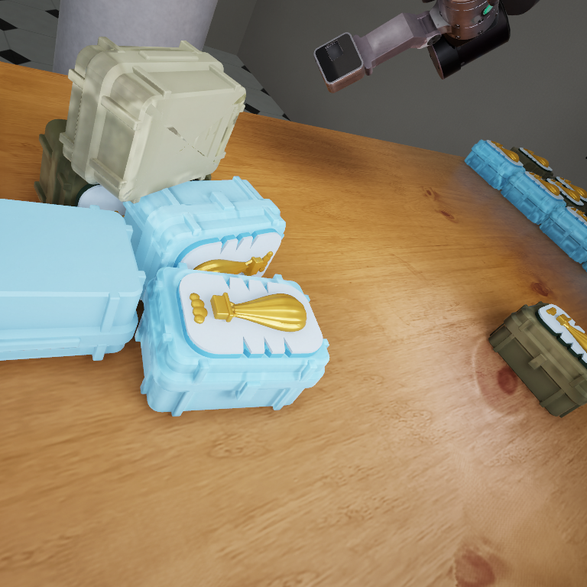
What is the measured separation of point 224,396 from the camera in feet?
0.791

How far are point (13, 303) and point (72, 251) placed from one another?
3.7 cm

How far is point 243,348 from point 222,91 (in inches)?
5.49

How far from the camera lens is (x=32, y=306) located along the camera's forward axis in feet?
0.630

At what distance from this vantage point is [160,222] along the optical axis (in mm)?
242

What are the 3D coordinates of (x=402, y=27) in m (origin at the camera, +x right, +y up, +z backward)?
(0.109, 0.266, -0.447)

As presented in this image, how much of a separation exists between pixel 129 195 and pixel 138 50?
71 millimetres

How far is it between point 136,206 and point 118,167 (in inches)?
1.51

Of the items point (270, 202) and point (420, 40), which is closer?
point (270, 202)

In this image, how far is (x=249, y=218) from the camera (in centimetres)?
28.2

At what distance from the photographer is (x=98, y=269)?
0.695ft

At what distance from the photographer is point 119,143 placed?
0.215 metres

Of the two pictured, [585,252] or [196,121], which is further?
[585,252]

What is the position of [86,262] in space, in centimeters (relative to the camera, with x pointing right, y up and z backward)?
(-9.8, 1.5, -21.1)

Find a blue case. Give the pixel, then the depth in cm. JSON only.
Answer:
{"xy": [206, 314], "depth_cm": 22.1}

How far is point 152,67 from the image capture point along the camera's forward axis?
0.217 meters

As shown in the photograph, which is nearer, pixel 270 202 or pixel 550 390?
pixel 270 202

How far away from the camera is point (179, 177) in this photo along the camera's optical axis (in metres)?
0.266

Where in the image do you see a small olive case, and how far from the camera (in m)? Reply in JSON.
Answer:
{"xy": [521, 338], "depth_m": 0.411}
